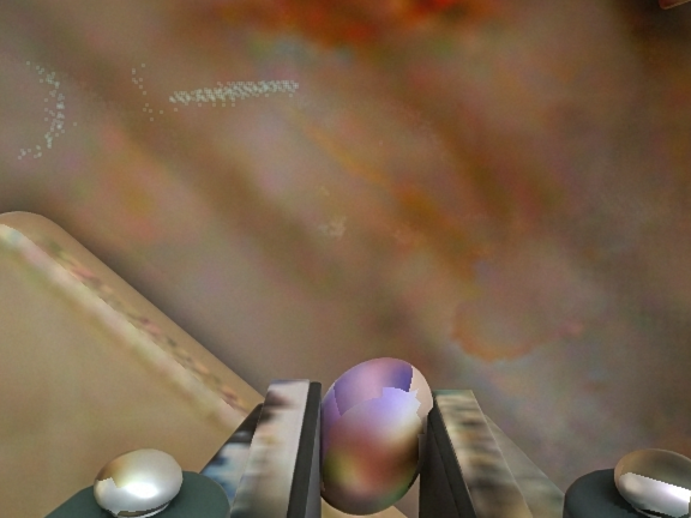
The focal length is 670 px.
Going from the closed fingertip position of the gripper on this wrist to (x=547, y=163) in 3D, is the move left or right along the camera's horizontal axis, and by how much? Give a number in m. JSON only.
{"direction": "right", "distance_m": 0.037}

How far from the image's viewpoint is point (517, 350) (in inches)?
5.57

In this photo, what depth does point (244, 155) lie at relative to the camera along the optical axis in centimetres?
13.5

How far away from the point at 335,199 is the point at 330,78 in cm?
2.4

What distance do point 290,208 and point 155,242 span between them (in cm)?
2.9

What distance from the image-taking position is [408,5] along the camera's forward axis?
129 millimetres

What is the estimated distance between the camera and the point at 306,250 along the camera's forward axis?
0.455 ft

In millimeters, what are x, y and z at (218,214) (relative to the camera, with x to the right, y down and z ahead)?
(-26, -9, 138)

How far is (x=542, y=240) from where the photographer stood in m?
0.137

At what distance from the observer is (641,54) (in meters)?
0.129

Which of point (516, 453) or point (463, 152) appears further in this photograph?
point (463, 152)

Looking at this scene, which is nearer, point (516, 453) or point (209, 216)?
point (516, 453)

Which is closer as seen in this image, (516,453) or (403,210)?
(516,453)

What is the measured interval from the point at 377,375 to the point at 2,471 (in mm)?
94

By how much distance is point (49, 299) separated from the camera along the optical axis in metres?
0.125

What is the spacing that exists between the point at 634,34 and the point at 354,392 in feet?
0.309

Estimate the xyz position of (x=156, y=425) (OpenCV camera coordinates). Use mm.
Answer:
(-36, 32, 129)

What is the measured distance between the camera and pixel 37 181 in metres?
0.137

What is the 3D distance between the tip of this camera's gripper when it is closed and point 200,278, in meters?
0.066

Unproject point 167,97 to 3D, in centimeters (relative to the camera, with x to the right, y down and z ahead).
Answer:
(-3.5, -3.2, 13.3)

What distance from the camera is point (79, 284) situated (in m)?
0.125

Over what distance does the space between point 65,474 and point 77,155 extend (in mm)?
63

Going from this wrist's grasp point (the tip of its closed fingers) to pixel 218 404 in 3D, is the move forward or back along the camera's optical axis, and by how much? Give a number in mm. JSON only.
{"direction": "forward", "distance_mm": 40}

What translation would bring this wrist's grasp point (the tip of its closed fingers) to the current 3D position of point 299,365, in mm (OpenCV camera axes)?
(-13, -3, 56)

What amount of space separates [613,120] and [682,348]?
0.050 meters
